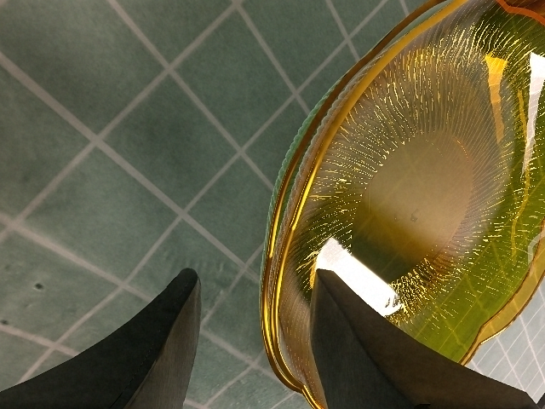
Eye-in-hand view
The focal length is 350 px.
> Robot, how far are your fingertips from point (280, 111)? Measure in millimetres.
90 mm
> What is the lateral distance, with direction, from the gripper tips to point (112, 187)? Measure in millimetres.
58 mm left
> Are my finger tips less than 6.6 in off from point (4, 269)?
yes
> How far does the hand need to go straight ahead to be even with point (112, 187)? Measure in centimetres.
3.4 cm
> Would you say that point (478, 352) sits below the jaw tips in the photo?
yes
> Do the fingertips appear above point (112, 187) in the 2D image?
no
